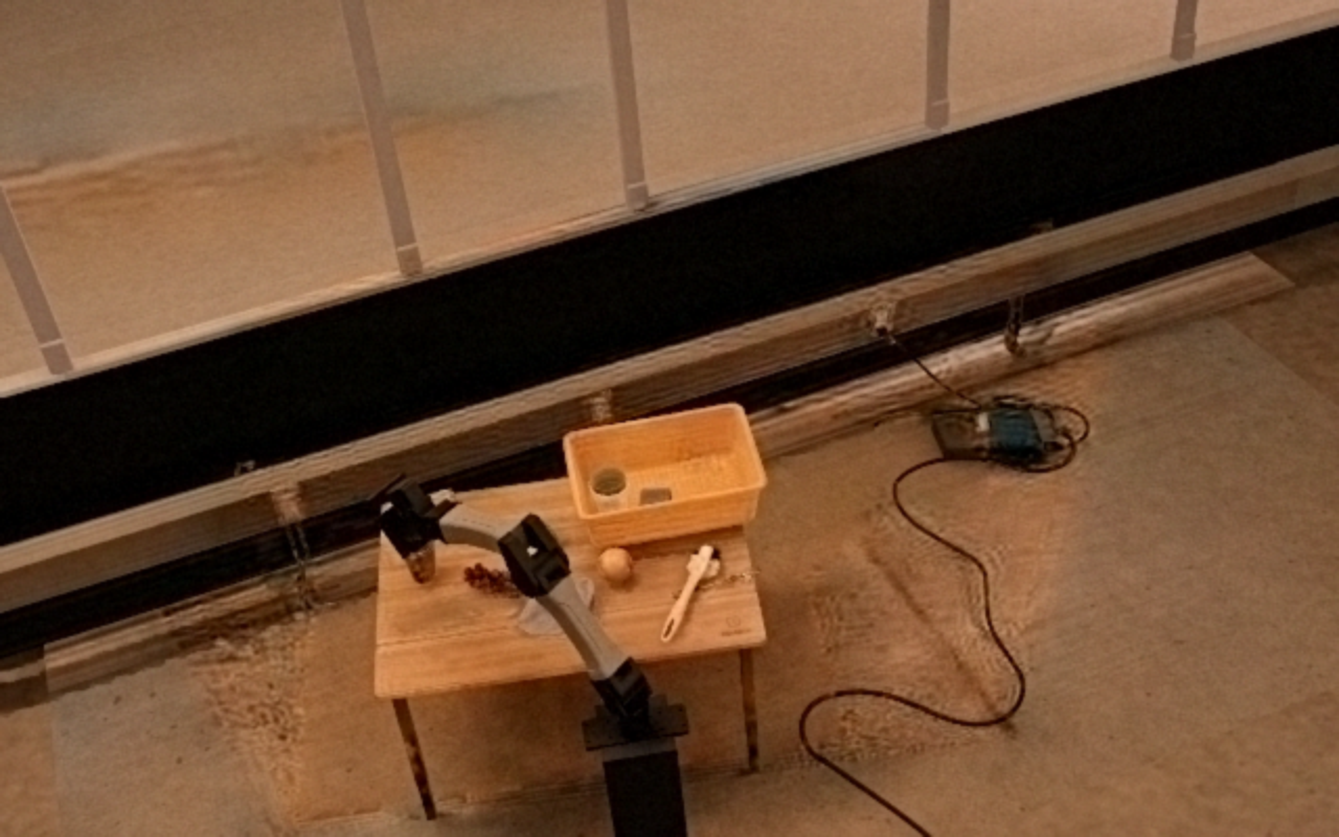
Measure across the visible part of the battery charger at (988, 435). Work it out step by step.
Actual size ≈ 27.8 cm
Edge pixels: (935, 439), (1039, 432)
Size in the image = sqrt((1039 - 935)^2 + (439 - 432)^2) = 104 px
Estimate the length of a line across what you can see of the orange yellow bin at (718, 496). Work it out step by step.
Actual size ≈ 41.0 cm
Edge pixels: (571, 493), (759, 459)
Size in the image = sqrt((759 - 571)^2 + (493 - 459)^2) = 191 px
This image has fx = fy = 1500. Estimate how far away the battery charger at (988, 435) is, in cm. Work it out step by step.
Depth = focal length * actual size / size in the image = 1500 * 27.8 / 104 = 401.0 cm
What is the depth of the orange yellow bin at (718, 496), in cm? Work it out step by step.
Depth = focal length * actual size / size in the image = 1500 * 41.0 / 191 = 322.0 cm
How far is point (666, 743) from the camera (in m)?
2.81
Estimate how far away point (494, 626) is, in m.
3.08
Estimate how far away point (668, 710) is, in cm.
286.1
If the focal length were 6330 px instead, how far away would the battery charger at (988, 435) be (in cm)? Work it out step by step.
Depth = focal length * actual size / size in the image = 6330 * 27.8 / 104 = 1692.1 cm
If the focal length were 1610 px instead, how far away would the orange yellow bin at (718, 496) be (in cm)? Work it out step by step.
Depth = focal length * actual size / size in the image = 1610 * 41.0 / 191 = 345.6 cm
